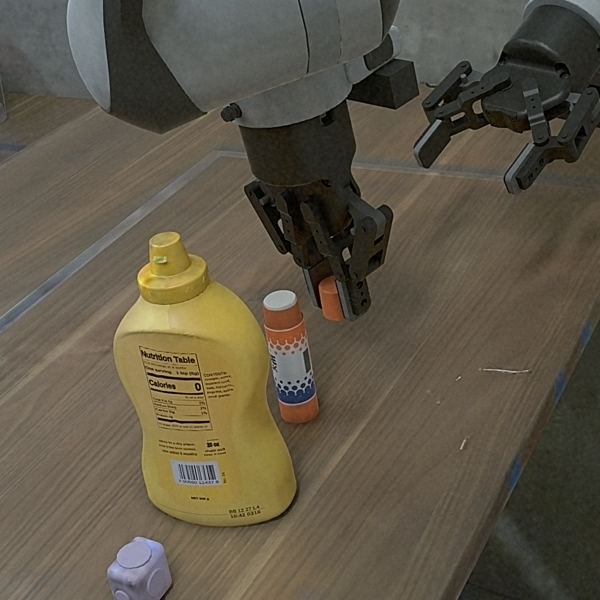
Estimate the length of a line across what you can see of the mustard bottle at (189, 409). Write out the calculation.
Physical size ≈ 8.0 cm
Edge pixels: (139, 421), (266, 393)
Size in pixels = √((266 - 139)² + (421 - 393)²) = 130 px
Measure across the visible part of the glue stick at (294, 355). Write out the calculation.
Physical size ≈ 2.7 cm
Edge pixels: (270, 360), (309, 353)
Size in pixels = √((309 - 270)² + (360 - 353)²) = 40 px
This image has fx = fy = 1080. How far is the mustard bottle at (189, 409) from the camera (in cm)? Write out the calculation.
Depth = focal length · physical size / size in pixels = 1080 · 8.0 / 130 = 66.5 cm
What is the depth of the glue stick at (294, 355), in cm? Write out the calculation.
Depth = focal length · physical size / size in pixels = 1080 · 2.7 / 40 = 72.9 cm
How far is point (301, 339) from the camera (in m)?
0.736
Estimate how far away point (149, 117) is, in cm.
56.2
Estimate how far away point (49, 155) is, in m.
1.270
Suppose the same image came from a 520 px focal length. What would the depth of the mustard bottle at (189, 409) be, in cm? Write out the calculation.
Depth = focal length · physical size / size in pixels = 520 · 8.0 / 130 = 32.0 cm
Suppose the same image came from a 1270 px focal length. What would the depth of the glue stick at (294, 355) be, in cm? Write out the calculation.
Depth = focal length · physical size / size in pixels = 1270 · 2.7 / 40 = 85.7 cm
